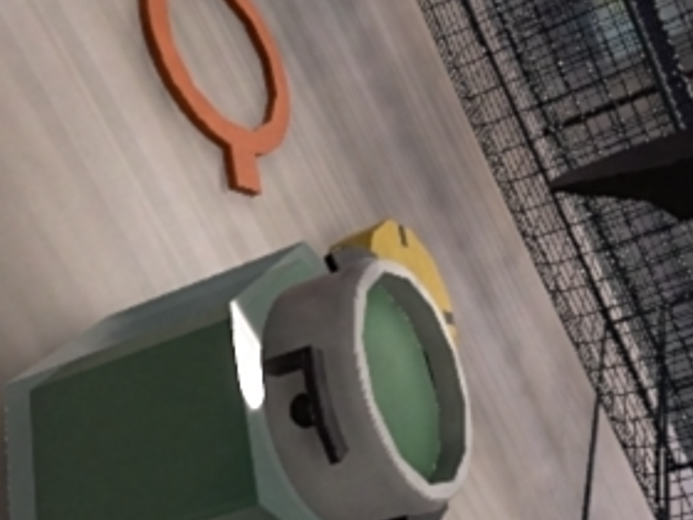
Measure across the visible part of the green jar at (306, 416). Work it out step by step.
Actual size ≈ 8.6 cm
Endpoints: (5, 416), (470, 416)
Size in pixels = 470 − 5 = 465 px
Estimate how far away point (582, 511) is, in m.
0.44
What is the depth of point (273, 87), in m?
0.30
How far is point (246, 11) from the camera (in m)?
0.30
